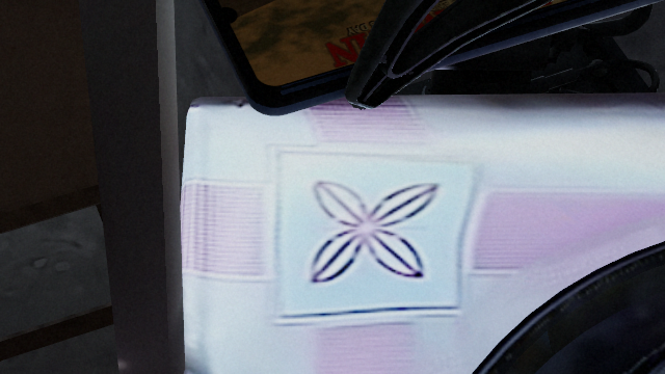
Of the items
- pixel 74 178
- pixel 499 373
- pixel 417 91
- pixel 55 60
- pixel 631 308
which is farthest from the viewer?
pixel 55 60

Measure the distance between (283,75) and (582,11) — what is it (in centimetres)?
9.6

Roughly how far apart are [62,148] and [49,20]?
0.435ft

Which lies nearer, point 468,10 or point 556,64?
point 468,10

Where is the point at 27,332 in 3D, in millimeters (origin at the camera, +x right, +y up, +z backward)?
(-250, -120, -1105)

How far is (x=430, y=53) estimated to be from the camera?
389mm

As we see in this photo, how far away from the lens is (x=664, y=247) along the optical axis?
0.416 metres

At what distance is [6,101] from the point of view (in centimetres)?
100.8

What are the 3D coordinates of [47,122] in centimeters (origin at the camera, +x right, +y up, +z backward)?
(-21.1, 4.8, -99.5)

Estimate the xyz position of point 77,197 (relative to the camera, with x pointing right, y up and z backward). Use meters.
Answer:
(-0.182, -0.008, -0.962)

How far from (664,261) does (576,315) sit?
0.034 meters

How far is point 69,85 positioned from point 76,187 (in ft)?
0.322

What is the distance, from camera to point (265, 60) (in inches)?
15.71

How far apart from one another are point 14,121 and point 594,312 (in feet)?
2.203

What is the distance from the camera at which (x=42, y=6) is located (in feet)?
3.506

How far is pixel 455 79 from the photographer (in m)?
0.816

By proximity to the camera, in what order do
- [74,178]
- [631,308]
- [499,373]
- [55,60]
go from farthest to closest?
1. [55,60]
2. [74,178]
3. [631,308]
4. [499,373]

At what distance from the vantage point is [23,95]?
1.011 m

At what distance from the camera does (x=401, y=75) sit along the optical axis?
0.389 metres

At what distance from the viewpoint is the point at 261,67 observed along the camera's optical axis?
1.304 feet

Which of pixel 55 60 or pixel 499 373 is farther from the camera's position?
pixel 55 60

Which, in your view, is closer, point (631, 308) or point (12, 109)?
point (631, 308)

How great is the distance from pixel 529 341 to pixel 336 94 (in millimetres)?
92
